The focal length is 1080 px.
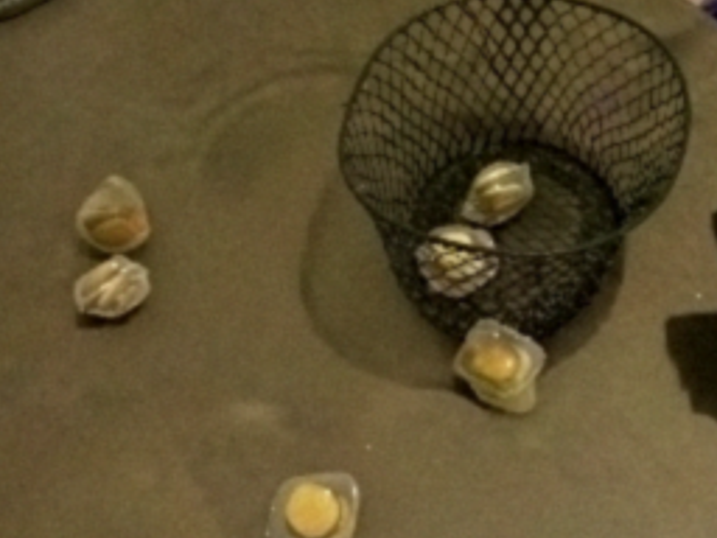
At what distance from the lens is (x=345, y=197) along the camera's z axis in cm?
67.2

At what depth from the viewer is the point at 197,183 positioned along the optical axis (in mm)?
694

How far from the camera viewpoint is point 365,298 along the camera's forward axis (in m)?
0.618

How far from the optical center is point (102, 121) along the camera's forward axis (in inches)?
29.25

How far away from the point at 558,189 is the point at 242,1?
303mm

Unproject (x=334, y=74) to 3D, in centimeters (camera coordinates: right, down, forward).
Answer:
(-1.5, -13.4, 75.1)

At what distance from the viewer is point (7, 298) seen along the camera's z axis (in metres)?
0.648

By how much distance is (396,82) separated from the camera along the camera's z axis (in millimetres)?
738

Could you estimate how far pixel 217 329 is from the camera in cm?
61.5

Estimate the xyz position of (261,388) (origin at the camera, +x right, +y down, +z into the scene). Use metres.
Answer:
(-0.052, 0.065, 0.586)

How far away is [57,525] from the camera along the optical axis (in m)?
0.545

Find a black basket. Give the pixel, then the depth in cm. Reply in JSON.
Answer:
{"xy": [609, 239], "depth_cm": 49.3}
